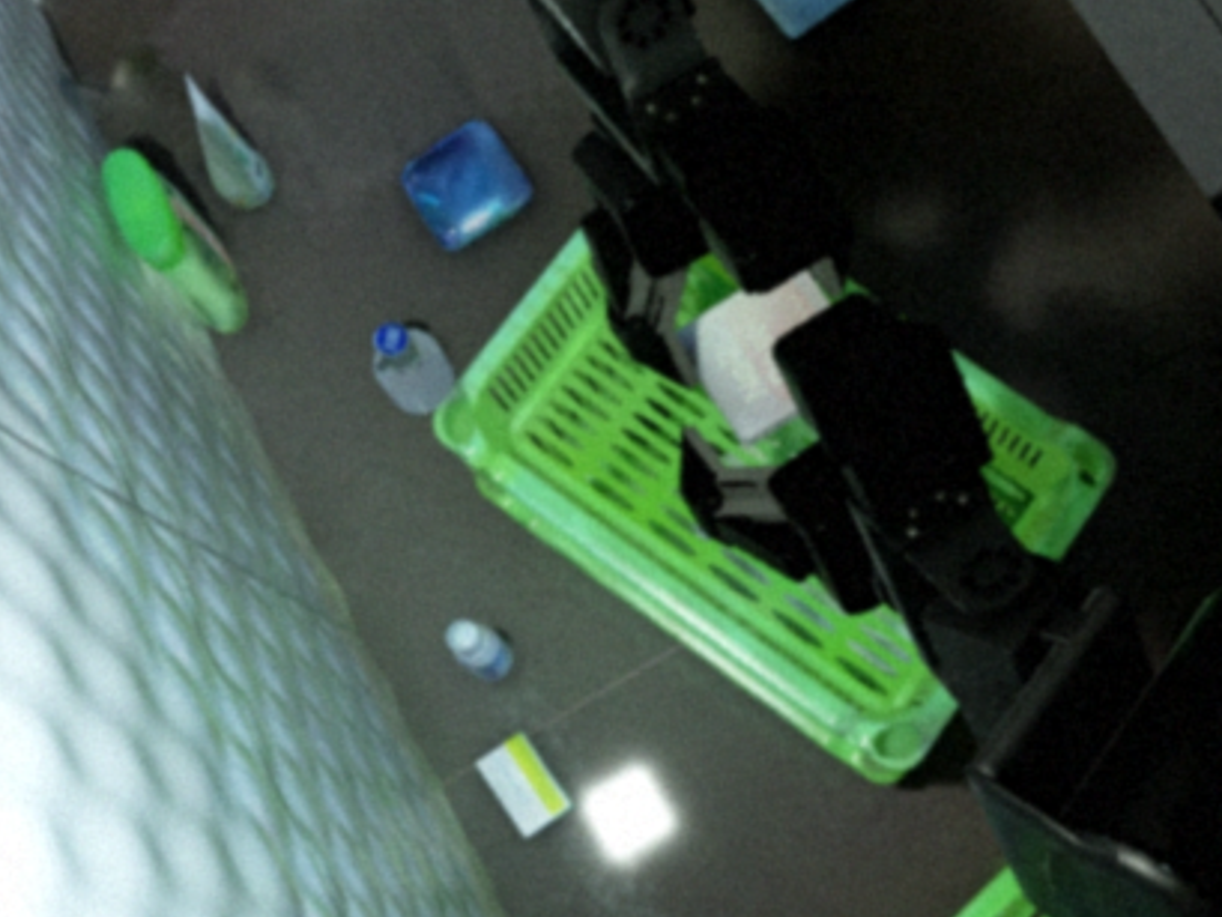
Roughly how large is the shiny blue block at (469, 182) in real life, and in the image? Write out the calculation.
True size ≈ 6.9 cm
Opposite edges: (421, 215), (510, 156)
Apparent size = sqrt((510 - 421)^2 + (215 - 156)^2) = 107 px
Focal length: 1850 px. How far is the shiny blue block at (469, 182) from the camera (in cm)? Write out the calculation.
Distance from the camera = focal length * true size / apparent size = 1850 * 6.9 / 107 = 119.3 cm
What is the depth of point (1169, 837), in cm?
56.5
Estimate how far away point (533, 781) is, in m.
1.082
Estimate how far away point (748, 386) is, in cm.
84.5
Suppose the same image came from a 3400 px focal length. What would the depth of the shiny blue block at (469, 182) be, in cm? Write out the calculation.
Distance from the camera = focal length * true size / apparent size = 3400 * 6.9 / 107 = 219.3 cm
